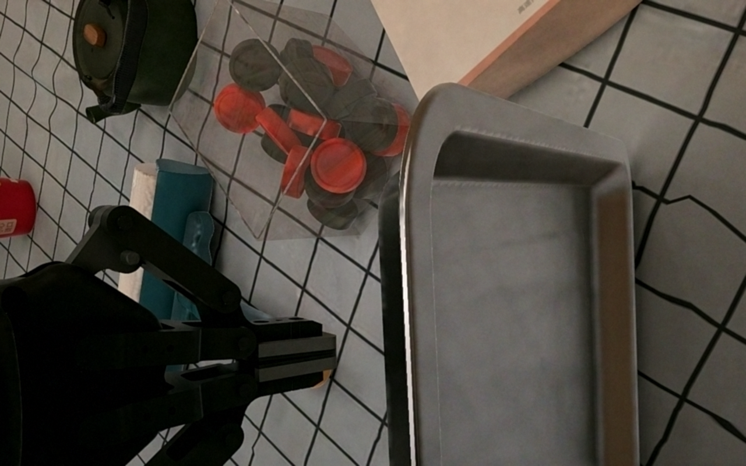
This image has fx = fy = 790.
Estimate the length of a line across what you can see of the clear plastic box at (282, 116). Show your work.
Real size: about 14.1 cm
Edge pixels: (202, 30), (374, 216)
Size in pixels = sqrt((374 - 202)^2 + (216 - 30)^2) = 253 px
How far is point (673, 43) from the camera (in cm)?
34.1
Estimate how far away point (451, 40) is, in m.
0.363
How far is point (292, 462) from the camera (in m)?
0.524
